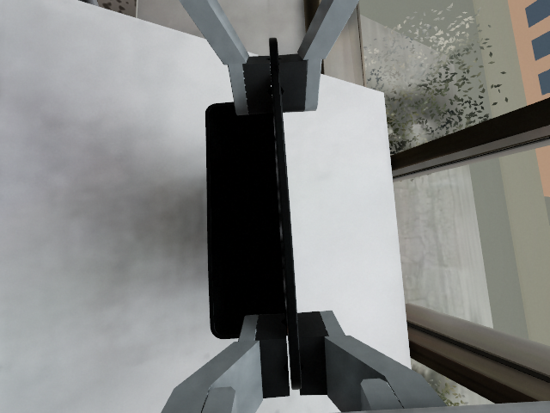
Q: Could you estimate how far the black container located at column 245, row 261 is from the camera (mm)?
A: 178 mm
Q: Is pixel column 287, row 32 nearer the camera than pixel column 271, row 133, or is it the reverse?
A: pixel column 271, row 133
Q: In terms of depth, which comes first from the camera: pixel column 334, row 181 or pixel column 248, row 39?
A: pixel column 334, row 181
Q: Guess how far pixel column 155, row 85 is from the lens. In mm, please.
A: 195 mm
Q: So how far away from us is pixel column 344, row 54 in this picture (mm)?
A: 1275 mm
